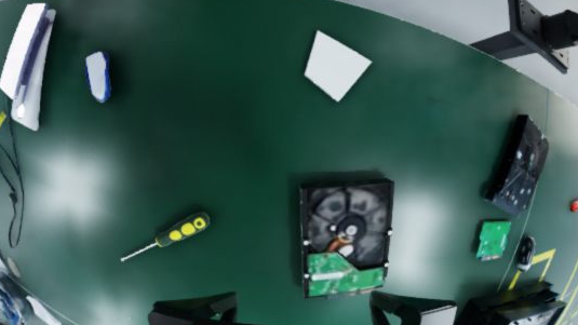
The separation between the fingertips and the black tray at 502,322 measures 370 millimeters.
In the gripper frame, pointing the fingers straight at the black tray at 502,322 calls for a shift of 314 millimeters to the right and 168 millimeters down.
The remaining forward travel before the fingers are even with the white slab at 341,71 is 85 millimeters.
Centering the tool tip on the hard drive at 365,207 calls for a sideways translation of 65 millimeters to the right.
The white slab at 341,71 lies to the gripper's right.
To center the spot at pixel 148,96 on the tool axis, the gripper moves 176 millimeters to the left and 174 millimeters up.
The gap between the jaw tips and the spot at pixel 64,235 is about 374 millimeters.
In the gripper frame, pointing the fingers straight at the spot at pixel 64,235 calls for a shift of 363 millimeters to the left and 24 millimeters down.
